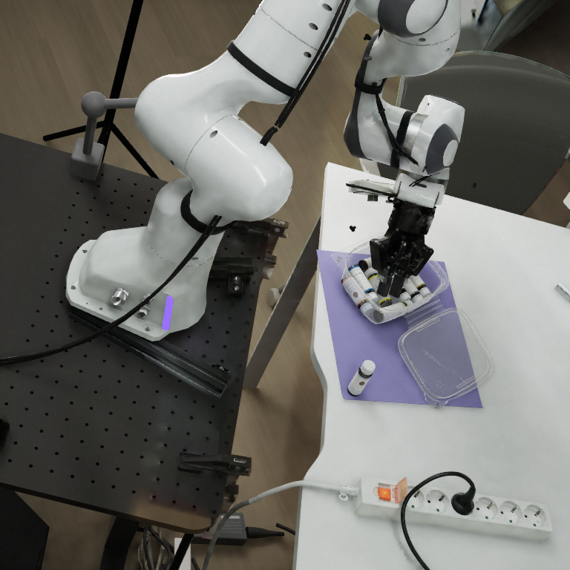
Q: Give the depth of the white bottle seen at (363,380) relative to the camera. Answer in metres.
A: 1.9 m
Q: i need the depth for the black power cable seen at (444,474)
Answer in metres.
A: 1.7 m
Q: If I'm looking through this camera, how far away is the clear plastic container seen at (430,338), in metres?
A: 2.0 m
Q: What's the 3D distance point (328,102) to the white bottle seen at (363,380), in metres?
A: 1.8 m
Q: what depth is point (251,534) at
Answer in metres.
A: 2.5 m
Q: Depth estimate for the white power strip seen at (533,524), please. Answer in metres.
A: 1.8 m
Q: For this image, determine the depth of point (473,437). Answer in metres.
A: 1.9 m
